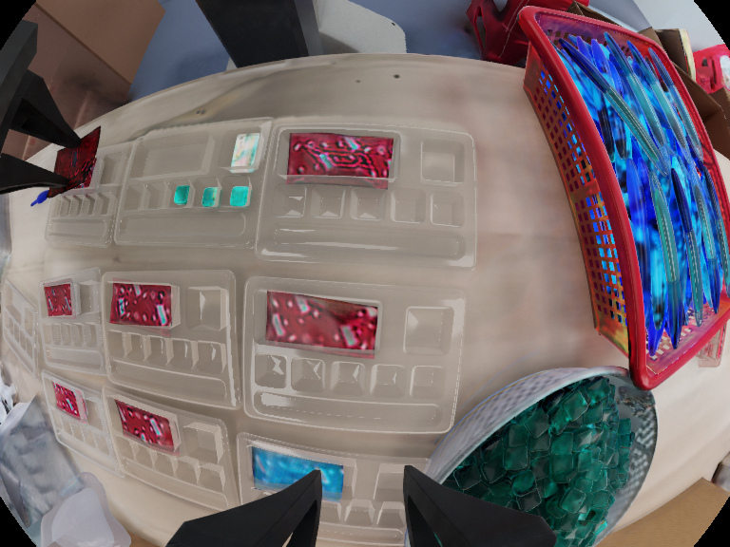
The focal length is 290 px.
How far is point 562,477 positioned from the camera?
0.13 m

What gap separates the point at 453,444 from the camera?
170mm

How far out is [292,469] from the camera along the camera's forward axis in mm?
190

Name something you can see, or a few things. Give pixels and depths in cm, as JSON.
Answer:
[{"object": "red packet", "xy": [316, 151], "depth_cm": 19.3}, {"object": "clear tray", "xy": [182, 464], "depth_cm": 19.4}]

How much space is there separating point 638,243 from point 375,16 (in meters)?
0.77

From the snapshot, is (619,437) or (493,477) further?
(619,437)

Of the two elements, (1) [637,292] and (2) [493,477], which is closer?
(1) [637,292]

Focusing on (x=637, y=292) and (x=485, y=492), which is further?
(x=485, y=492)

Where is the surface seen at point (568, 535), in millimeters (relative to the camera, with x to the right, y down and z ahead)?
(153, 196, 119)

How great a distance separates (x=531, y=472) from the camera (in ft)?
0.47

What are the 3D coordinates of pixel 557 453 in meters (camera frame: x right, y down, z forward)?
(0.133, 0.124, 0.146)

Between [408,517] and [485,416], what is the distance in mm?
105

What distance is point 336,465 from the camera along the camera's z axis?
19.3 cm

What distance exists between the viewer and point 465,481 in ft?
0.50

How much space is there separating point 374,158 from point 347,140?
0.02m

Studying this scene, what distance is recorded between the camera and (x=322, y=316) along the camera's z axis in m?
0.19

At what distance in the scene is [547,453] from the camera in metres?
0.15

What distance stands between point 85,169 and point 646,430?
0.50 m
